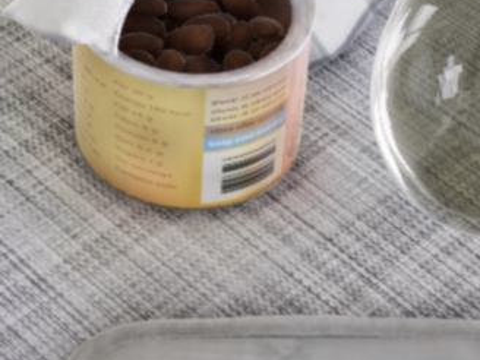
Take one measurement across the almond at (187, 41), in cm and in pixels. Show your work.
True span ~ 1.1 cm
Opposite edges: (187, 26), (187, 57)
Span in pixels = 57 - 26 = 31 px
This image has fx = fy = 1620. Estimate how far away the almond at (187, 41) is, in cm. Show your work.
Depth = focal length * true span / span in pixels = 1620 * 1.1 / 31 = 57.5 cm
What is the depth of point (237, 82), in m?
0.54
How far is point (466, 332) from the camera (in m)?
0.54
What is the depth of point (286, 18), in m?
0.60
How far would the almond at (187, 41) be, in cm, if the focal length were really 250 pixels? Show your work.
Depth = focal length * true span / span in pixels = 250 * 1.1 / 31 = 8.9 cm
